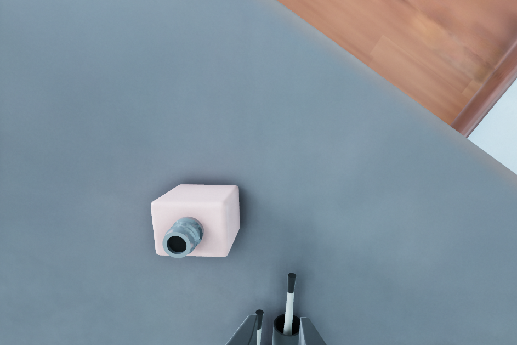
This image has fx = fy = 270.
Along the gripper's pointing direction, point [297, 223] lies ahead of the fingertips by 5 centimetres.
In the camera picture, the jaws need to travel toward the pink square bottle by going up.
Relative to my fingers, the pink square bottle is on my left.
